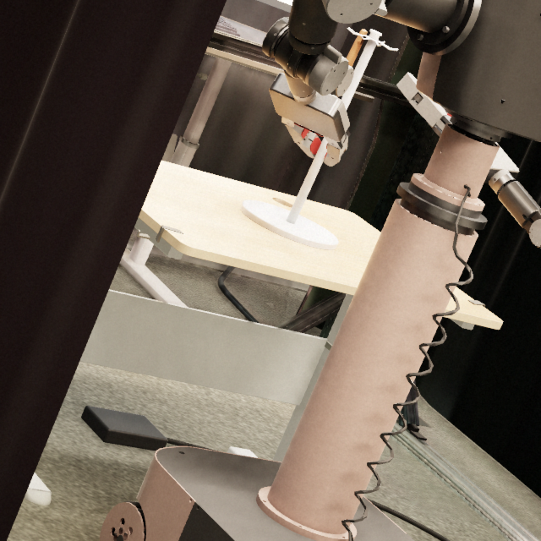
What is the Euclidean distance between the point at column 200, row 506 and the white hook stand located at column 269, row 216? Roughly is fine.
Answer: 0.8m
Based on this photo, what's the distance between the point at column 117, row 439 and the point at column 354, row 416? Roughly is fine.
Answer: 1.0m
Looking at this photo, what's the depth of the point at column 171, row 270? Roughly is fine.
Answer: 6.2m
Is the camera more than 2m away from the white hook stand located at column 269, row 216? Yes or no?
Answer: Yes
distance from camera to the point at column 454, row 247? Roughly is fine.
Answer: 3.6m
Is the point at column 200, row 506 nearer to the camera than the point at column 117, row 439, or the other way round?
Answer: The point at column 200, row 506
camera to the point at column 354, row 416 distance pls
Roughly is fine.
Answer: 3.7m
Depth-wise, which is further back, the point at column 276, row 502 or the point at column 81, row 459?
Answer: The point at column 81, row 459
